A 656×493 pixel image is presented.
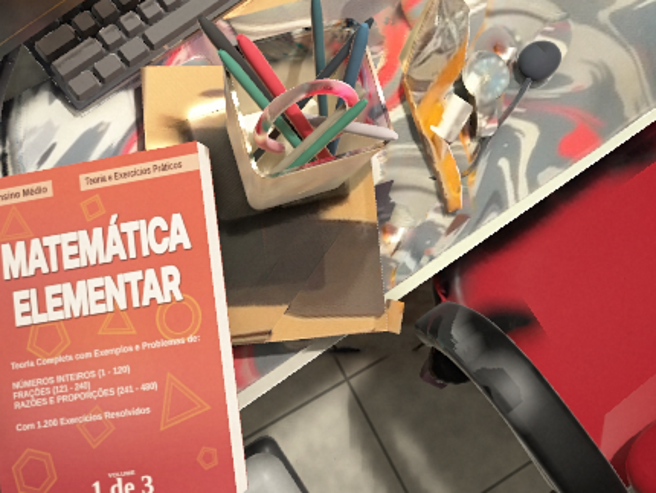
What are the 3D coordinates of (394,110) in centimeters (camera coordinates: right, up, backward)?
(5.9, 12.0, -60.2)

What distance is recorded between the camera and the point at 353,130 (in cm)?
47.1

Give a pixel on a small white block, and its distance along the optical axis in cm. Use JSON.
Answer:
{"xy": [455, 113], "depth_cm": 58.1}

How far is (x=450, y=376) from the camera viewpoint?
0.984 m

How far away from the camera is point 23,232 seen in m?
0.522

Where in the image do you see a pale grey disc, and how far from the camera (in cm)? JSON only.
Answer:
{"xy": [488, 72], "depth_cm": 59.0}

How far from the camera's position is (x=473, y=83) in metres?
0.586

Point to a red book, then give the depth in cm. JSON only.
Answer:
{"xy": [86, 354], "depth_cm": 50.7}

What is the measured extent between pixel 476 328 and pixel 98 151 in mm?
421

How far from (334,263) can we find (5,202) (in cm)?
25.0

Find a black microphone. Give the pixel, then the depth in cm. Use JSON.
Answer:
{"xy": [531, 58], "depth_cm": 59.2}

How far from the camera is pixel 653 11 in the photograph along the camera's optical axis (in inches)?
25.35

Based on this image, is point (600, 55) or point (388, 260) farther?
point (600, 55)

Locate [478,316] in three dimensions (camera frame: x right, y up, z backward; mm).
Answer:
(166, -77, -759)

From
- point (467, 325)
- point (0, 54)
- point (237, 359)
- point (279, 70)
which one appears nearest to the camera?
point (0, 54)

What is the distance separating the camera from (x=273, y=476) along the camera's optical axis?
112.4cm

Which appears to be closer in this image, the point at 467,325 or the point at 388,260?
the point at 388,260

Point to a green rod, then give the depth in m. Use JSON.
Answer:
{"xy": [356, 110], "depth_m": 0.462}

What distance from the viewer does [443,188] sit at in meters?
0.583

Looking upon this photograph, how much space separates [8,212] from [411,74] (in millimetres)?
333

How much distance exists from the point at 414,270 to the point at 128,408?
248mm

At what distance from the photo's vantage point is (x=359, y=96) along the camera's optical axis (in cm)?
46.3
